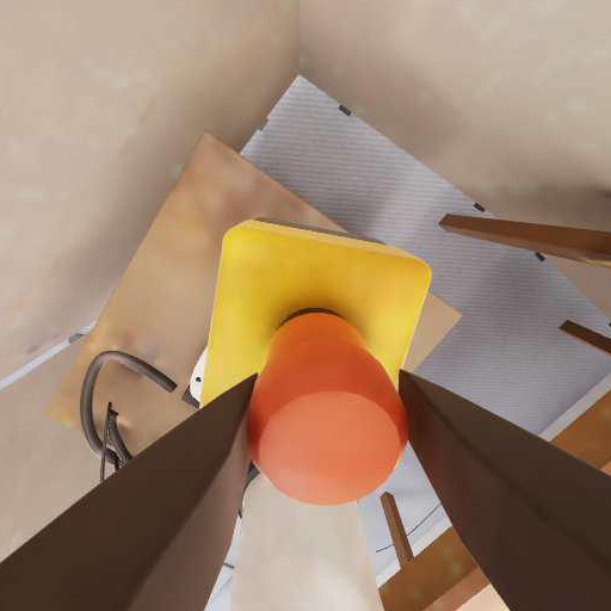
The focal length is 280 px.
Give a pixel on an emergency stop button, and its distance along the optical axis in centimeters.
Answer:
[349,301], 9.7 centimeters

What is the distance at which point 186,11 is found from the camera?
250mm

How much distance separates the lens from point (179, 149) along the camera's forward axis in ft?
1.497

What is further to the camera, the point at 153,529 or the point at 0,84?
the point at 0,84

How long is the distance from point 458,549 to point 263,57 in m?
0.859

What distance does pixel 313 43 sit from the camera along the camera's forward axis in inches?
20.49

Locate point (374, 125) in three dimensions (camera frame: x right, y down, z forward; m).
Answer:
(0.200, -0.553, 0.748)

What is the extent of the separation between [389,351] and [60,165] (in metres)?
0.377

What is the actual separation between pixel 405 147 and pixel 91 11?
79.6 cm

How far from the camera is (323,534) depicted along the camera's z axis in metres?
0.235

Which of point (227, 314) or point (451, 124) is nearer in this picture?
point (227, 314)

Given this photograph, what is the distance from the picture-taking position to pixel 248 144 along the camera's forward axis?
2.594 ft

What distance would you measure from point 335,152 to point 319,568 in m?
0.907

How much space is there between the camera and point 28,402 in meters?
0.634

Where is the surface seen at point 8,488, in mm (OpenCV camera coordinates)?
(-637, 367, 647)

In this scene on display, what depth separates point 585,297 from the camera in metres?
1.069

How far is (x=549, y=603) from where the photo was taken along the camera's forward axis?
4.1cm
